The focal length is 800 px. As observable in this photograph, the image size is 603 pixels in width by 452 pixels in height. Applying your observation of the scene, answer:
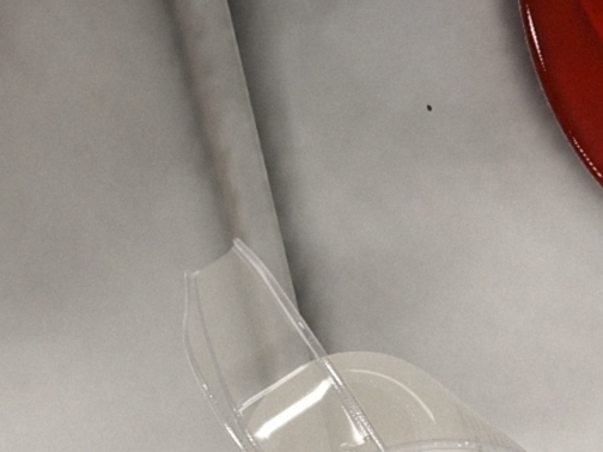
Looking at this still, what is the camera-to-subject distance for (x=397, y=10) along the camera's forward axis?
0.287 metres

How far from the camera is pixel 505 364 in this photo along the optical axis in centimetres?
31.6

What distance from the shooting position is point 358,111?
29.1 cm

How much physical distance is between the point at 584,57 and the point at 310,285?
120 mm

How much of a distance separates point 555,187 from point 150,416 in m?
0.173

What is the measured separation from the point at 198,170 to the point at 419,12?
3.71 inches

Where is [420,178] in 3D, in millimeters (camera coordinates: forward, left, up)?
(298, -43, 17)

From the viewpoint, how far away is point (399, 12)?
0.941 ft

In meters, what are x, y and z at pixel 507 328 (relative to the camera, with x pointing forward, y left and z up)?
(0.314, -0.079, -0.040)

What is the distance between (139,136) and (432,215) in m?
0.111

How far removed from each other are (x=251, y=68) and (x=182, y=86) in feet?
0.084

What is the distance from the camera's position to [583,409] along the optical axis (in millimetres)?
324

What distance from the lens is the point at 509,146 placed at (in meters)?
0.301

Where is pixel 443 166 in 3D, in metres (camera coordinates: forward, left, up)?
(0.299, -0.051, 0.021)

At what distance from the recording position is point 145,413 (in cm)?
29.4

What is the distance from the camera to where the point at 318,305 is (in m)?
0.302

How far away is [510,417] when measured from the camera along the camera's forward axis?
32.1 centimetres
